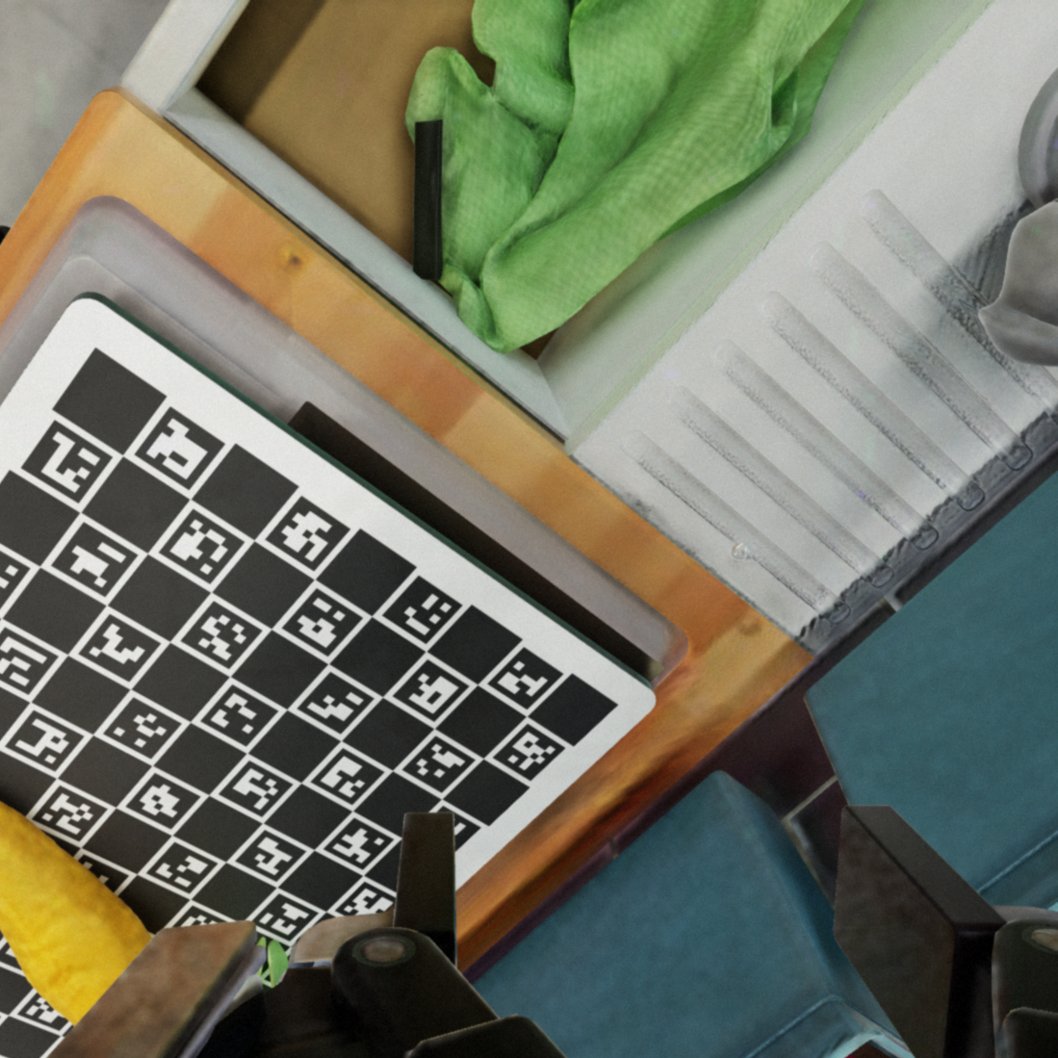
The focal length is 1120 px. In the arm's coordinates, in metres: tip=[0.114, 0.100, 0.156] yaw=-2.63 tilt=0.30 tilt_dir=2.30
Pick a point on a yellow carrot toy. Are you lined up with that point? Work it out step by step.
Yellow carrot toy: at (74, 955)
Spot straight below the gripper: (496, 417)
Offset right in the picture ≈ -0.133 m
Offset up in the picture ≈ -0.136 m
Picture right, in the arm's axes = (cos(yaw), sin(yaw)) = (cos(-2.63), sin(-2.63)) = (-0.872, -0.490)
Picture up, in the arm's axes = (-sin(yaw), cos(yaw)) = (0.490, -0.872)
Move = offset right × picture right + offset up × picture up = -0.133 × (-0.872, -0.490) + (-0.136) × (0.490, -0.872) = (0.049, 0.184) m
Target = tip + move = (0.114, 0.100) + (0.049, 0.184) = (0.163, 0.284) m
Length of the move = √(0.049² + 0.184²) = 0.190 m
Lined up (within 0.02 m)? 0.190 ≥ 0.02, so no
